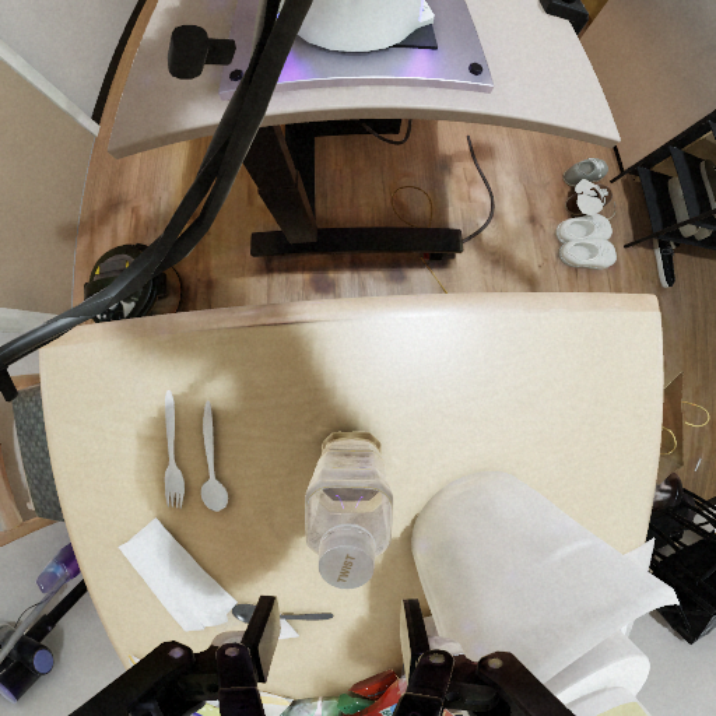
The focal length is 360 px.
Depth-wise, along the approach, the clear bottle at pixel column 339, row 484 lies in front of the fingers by 8.6 centimetres.
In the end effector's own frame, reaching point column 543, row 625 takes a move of 10.8 centimetres to the right, 3.0 centimetres down and 0.7 centimetres forward.
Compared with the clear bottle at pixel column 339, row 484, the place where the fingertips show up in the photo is lower.
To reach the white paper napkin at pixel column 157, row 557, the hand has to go left.
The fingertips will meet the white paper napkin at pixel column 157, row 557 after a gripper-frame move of 26.1 centimetres to the left, 14.0 centimetres down and 25.7 centimetres forward.
